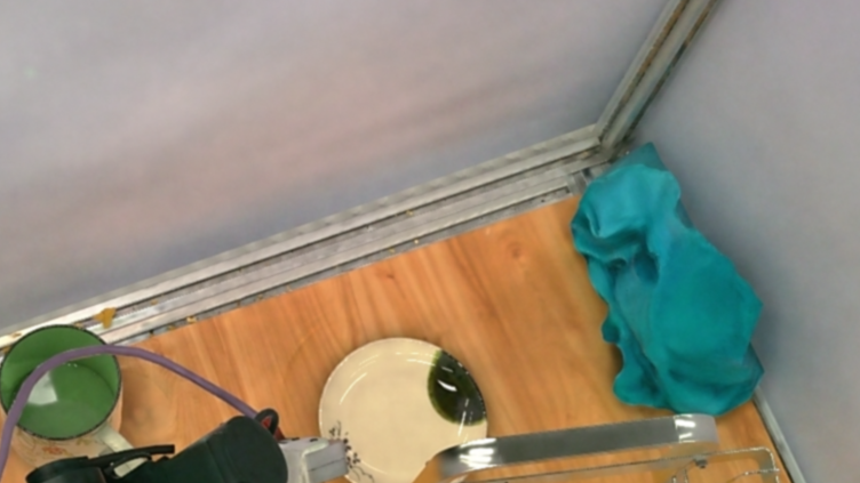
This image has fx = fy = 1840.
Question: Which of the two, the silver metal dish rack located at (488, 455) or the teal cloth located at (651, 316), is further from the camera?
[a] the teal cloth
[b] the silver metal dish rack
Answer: [a]

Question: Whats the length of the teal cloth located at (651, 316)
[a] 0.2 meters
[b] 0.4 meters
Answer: [a]

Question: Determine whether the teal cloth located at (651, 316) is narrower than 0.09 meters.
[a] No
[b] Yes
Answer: [a]

